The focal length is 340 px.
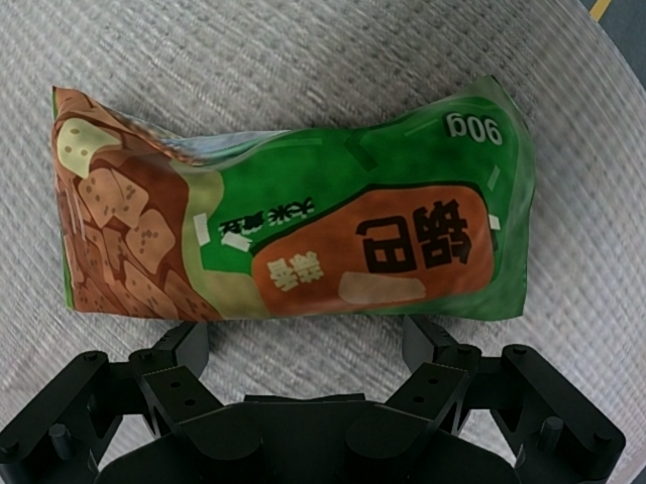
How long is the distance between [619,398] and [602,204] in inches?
5.96

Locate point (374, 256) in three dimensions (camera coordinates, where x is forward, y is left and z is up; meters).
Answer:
(0.090, -0.014, -0.004)

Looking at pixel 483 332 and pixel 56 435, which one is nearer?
pixel 56 435

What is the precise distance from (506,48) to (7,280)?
290 mm

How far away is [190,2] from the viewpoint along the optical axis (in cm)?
12.2

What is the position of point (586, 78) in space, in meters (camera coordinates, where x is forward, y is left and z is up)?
(0.132, -0.144, 0.086)

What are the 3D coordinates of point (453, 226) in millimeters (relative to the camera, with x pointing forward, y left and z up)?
(87, -35, 4)

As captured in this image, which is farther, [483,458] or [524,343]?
[524,343]

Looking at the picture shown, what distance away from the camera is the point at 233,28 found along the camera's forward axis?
0.124 metres

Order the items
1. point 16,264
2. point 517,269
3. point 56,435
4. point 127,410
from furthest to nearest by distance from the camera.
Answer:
1. point 16,264
2. point 517,269
3. point 127,410
4. point 56,435

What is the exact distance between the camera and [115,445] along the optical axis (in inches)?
5.91

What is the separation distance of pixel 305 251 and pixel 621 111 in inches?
7.86

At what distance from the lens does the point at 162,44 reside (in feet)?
0.408

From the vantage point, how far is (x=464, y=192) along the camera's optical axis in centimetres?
8.9

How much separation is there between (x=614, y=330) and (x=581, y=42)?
0.171 meters

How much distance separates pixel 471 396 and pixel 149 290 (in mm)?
113

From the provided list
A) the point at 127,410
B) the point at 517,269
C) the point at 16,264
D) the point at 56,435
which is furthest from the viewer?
the point at 16,264

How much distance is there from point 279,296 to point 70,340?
13.6 centimetres

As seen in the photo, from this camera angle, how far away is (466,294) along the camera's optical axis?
0.353ft

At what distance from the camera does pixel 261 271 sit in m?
0.088

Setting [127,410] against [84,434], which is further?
[127,410]

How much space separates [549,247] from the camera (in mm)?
144

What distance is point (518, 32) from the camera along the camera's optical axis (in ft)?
0.418
